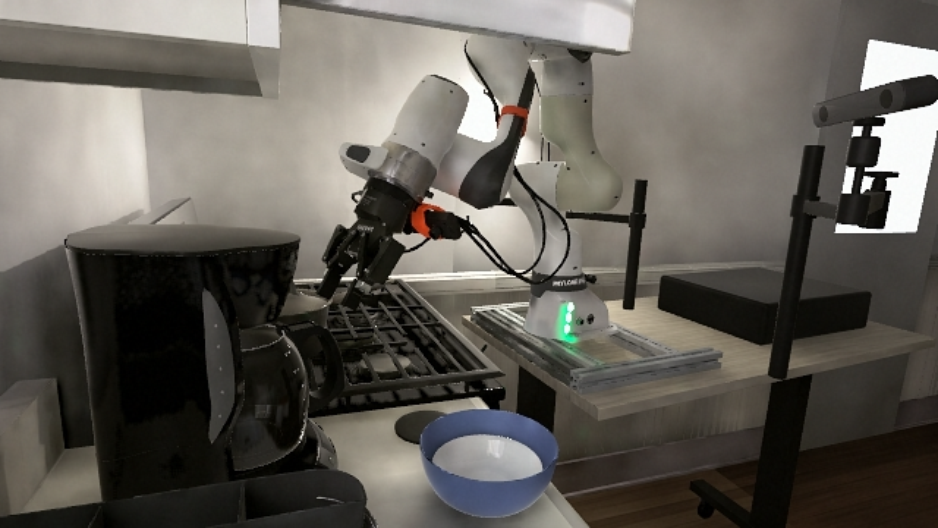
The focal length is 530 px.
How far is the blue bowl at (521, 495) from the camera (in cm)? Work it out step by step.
Real size ≈ 15.4 cm
Opposite edges: (422, 463), (555, 463)
Size in pixels = 555 - 422 = 133 px
Distance from the camera = focal length * real size / size in pixels = 530 * 15.4 / 133 = 61.4 cm
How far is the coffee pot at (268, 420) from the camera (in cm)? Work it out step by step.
Real size ≈ 16.2 cm
Opposite edges: (285, 456), (294, 322)
Size in pixels = sqrt((294 - 285)^2 + (456 - 322)^2) = 134 px
Distance from the camera = focal length * real size / size in pixels = 530 * 16.2 / 134 = 64.1 cm
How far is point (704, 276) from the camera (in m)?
1.607
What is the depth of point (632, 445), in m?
2.201
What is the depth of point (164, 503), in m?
0.392
